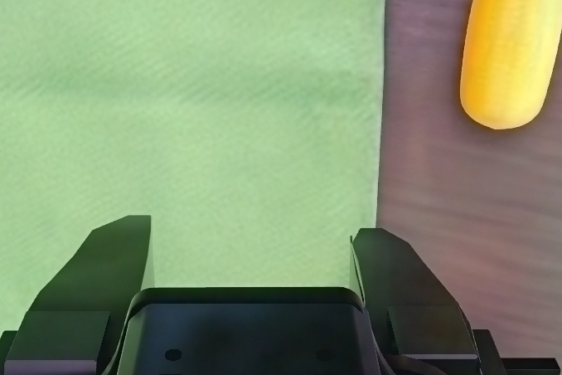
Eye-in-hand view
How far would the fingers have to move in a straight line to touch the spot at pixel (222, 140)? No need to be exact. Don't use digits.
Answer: four centimetres
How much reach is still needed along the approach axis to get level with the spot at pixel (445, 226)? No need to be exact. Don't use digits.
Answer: three centimetres
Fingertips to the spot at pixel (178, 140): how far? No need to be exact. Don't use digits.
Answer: five centimetres
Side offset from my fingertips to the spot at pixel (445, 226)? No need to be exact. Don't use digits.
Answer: five centimetres to the right
